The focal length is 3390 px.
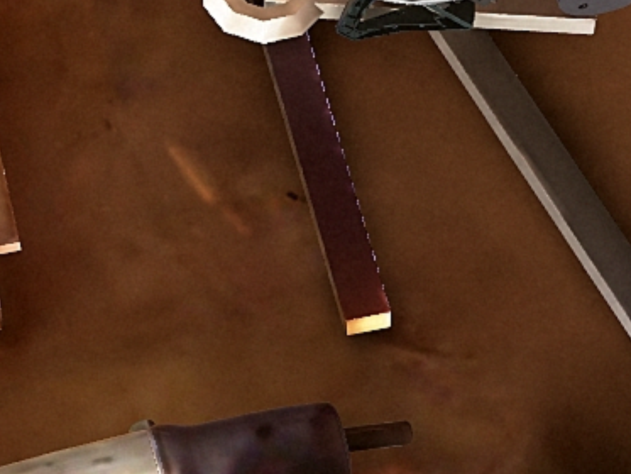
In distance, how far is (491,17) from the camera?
1908mm

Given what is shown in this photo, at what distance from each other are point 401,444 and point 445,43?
0.916 feet

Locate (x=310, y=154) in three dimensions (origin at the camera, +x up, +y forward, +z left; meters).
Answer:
(0.045, 1.867, 0.003)

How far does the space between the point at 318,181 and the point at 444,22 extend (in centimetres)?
11.3

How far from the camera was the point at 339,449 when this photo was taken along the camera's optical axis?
1709 mm

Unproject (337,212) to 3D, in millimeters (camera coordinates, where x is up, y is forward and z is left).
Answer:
(13, 1844, -12)

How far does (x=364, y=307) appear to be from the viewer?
5.926ft

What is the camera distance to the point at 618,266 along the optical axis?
5.961ft

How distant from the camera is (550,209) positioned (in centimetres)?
184.9

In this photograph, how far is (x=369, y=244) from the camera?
1.831 m

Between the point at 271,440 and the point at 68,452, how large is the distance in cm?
10.2

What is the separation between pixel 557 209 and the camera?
6.039 feet

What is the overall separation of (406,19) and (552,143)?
106 mm

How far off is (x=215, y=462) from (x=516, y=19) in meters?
0.355

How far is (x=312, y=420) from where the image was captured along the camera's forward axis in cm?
171.2

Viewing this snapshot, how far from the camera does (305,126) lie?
73.99 inches

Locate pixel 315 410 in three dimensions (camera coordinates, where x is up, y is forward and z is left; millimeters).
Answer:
(-88, 1718, 0)

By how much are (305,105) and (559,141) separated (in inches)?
5.62

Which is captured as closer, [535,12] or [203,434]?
[203,434]
